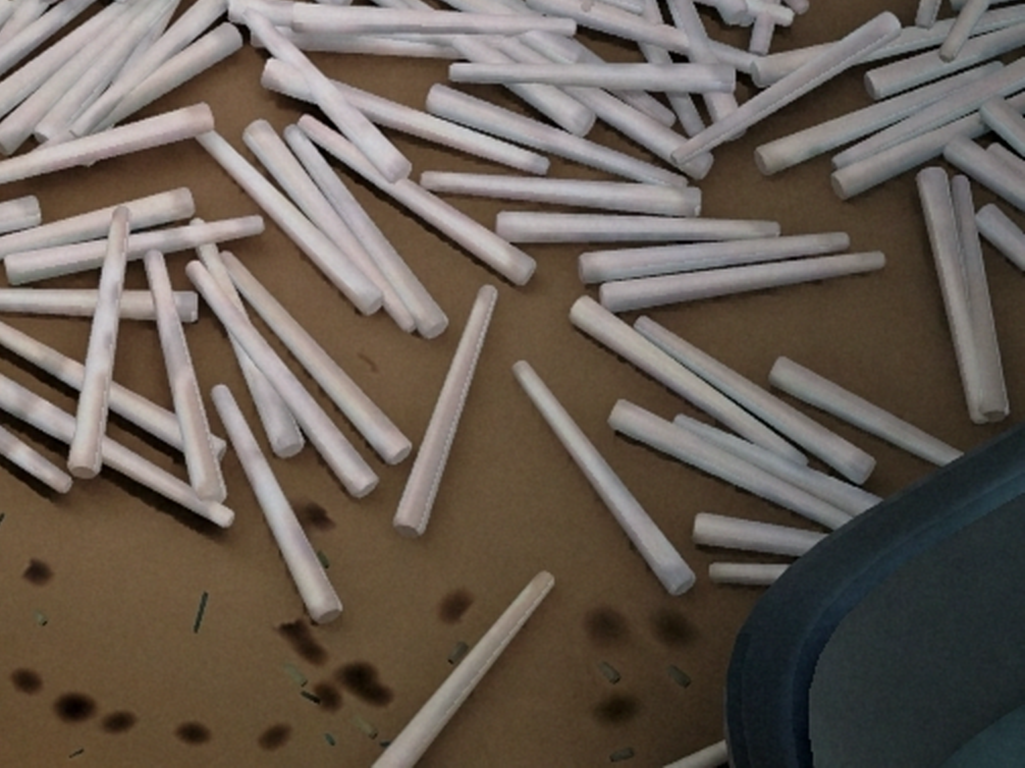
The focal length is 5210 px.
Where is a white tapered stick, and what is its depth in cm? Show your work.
Position in the image: (642, 76)
Edge pixels: (450, 78), (735, 78)
Size in the image = 735 - 450 = 285 px
Actual size ~ 5.3 cm
Depth = focal length * actual size / size in the image = 5210 * 5.3 / 285 = 96.9 cm
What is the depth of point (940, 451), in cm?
93.9
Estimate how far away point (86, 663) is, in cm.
92.0
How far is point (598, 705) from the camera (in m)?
0.917
